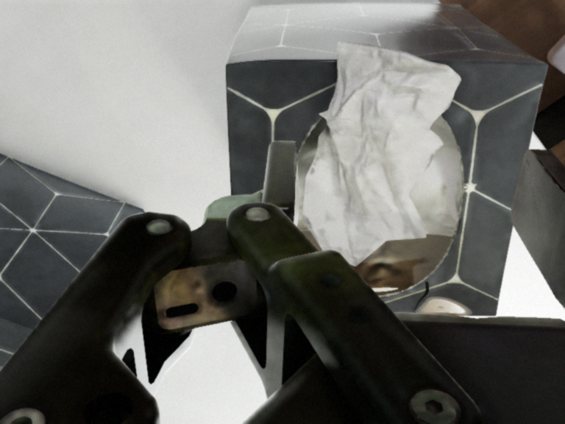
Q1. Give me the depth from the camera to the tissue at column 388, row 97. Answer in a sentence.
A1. The tissue at column 388, row 97 sits about 200 mm away.

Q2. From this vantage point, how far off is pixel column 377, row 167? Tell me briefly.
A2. Depth: 227 mm.

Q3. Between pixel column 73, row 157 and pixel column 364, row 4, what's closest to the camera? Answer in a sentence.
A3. Pixel column 364, row 4 is closest.

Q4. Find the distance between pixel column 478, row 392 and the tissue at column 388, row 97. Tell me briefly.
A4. approx 132 mm

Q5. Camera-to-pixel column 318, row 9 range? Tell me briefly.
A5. 308 mm, roughly.

